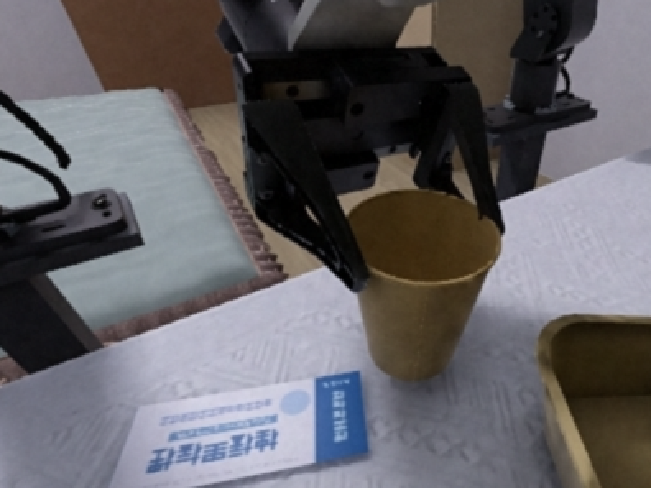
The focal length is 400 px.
Estimate how far the spot at <479, 171> lies from the spot at <597, 485> in the physical scene. Measure in m.
Answer: 0.138
Find the real distance, not the image one, between the spot at <148, 429> and the spot at <60, 337>. Measure in m.
Answer: 0.224
Please verify whether the lens is less than 0.3 m from the plain brown paper cup near <411, 326>.
Answer: yes
Check whether the spot at <477, 207> lies at a greater depth than the spot at <148, 429>.
Answer: no
Who's closer to the camera, the spot at <5, 301> or the spot at <597, 485>?
Answer: spot at <597, 485>
Which is nearer to the camera, would you say: the spot at <60, 337> or the spot at <479, 171>?
Answer: spot at <479, 171>
